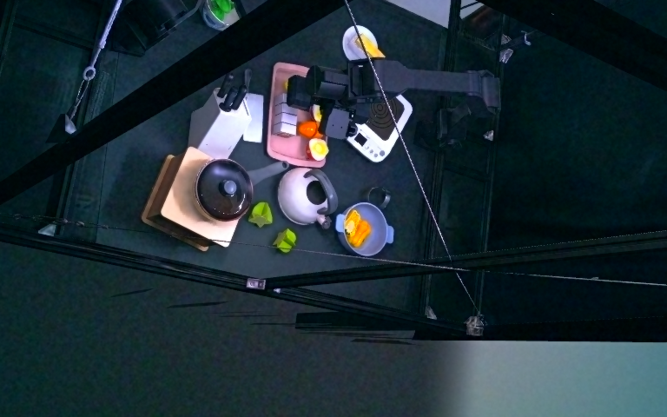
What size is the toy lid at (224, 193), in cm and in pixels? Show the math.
Real span ≈ 11.8 cm
Edges: (224, 159), (224, 221)
Span in pixels = 221 - 159 = 62 px
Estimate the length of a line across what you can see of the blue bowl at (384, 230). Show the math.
Real span ≈ 12.4 cm
Edges: (348, 208), (378, 252)
Span in pixels = √((378 - 348)² + (252 - 208)²) = 53 px
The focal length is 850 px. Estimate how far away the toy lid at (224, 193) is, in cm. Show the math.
Distance from the camera = focal length × real span / span in pixels = 850 × 11.8 / 62 = 161.8 cm
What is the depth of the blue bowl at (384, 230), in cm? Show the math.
Distance from the camera = focal length × real span / span in pixels = 850 × 12.4 / 53 = 198.9 cm
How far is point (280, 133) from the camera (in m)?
1.822
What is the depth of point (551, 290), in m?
1.906
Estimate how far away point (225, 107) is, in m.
1.625
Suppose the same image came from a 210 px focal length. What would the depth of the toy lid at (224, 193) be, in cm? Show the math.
Distance from the camera = focal length × real span / span in pixels = 210 × 11.8 / 62 = 40.0 cm
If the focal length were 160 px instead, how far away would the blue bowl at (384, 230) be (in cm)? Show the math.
Distance from the camera = focal length × real span / span in pixels = 160 × 12.4 / 53 = 37.4 cm
